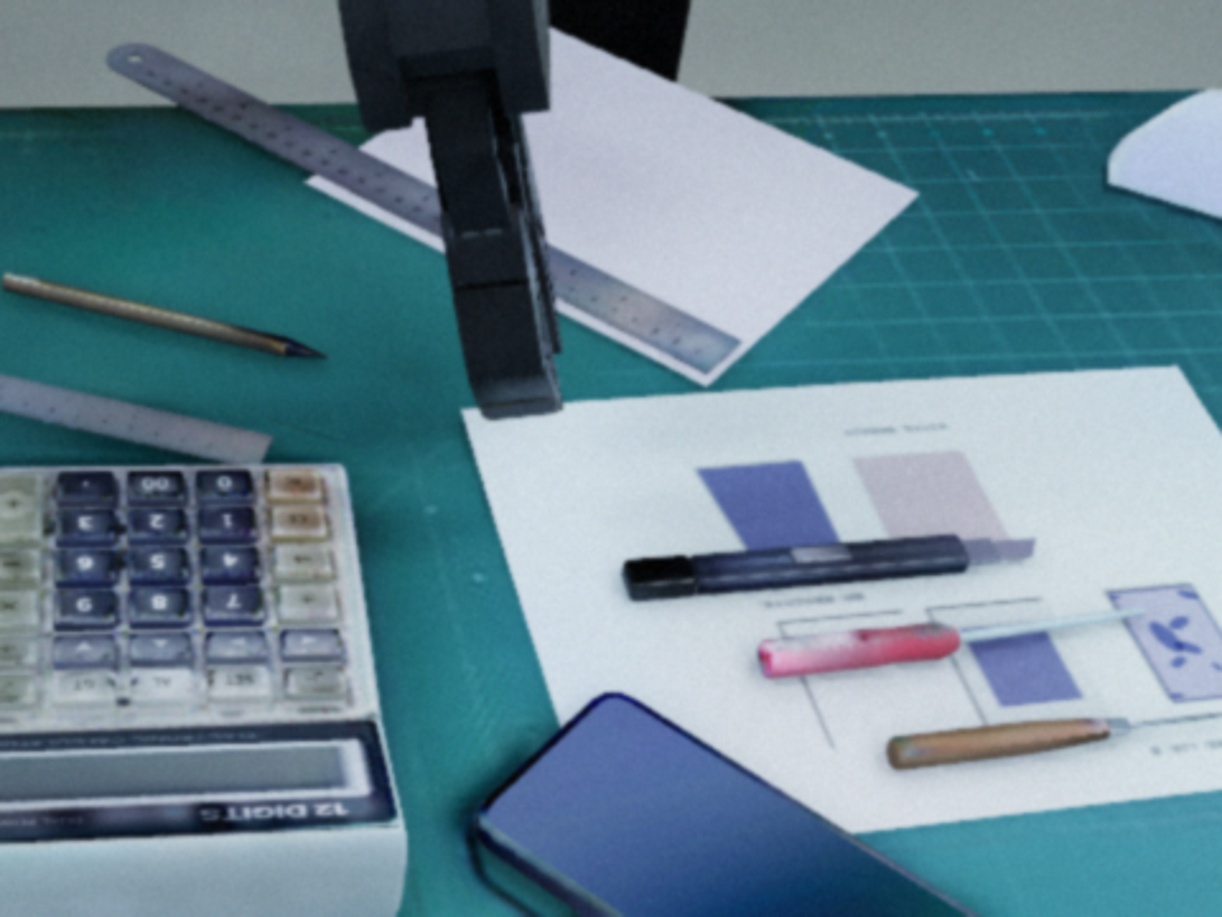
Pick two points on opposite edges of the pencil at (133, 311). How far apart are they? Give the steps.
Actual span ~ 13.1 cm
Edge pixels: (2, 280), (330, 358)
Apparent span = sqrt((330 - 2)**2 + (358 - 280)**2) = 337 px
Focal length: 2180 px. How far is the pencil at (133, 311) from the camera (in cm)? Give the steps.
Depth = focal length * actual span / apparent span = 2180 * 13.1 / 337 = 84.7 cm
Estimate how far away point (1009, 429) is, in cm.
84.6
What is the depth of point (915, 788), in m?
0.701
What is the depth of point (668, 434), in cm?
81.8
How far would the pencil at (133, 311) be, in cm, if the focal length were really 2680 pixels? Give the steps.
Depth = focal length * actual span / apparent span = 2680 * 13.1 / 337 = 104.2 cm
